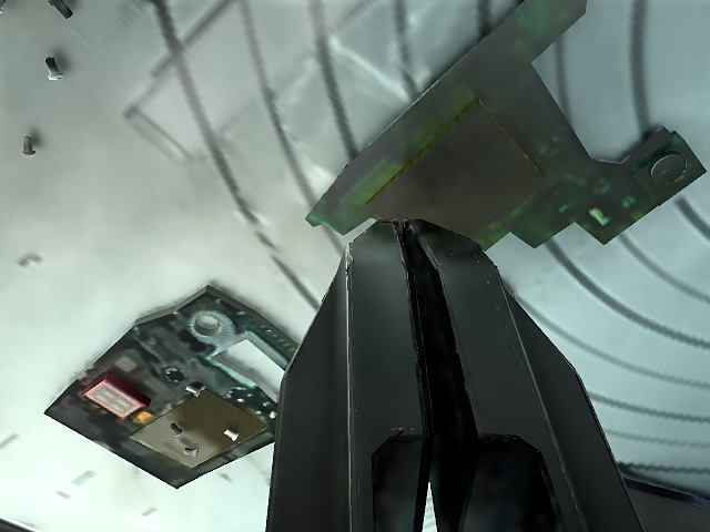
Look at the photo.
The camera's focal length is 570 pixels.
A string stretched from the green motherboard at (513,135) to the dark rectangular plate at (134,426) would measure 0.123 m.
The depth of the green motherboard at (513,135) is 0.105 m.
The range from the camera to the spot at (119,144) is 0.108 m.
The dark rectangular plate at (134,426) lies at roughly 0.156 m from the camera.
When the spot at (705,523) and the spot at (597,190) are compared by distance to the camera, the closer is the spot at (597,190).
